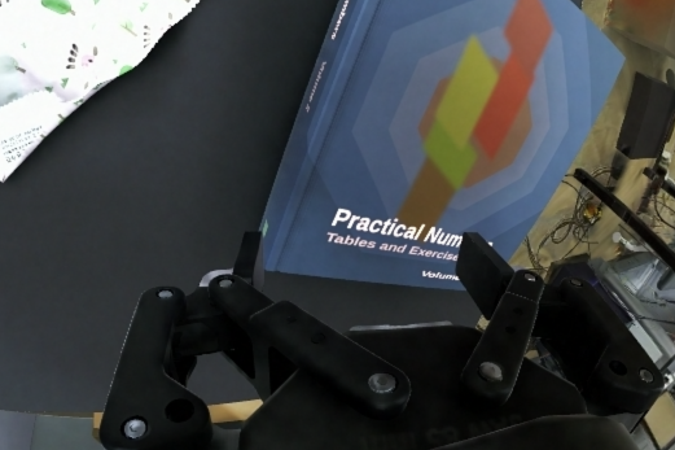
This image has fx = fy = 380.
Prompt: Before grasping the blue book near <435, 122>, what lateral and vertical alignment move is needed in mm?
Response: 51 millimetres right; 46 millimetres up

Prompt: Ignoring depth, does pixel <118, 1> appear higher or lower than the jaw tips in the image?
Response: higher

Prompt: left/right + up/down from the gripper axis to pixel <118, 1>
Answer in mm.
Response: 123 millimetres left; 119 millimetres up

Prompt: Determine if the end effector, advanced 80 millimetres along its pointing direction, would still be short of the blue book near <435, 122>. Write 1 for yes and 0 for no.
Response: 0

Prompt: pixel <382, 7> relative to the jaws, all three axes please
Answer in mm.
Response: 14 millimetres right; 106 millimetres up; 35 millimetres forward

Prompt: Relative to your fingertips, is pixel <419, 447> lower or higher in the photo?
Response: lower

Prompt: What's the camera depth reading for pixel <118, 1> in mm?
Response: 159 millimetres

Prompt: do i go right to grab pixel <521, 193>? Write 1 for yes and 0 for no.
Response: 1

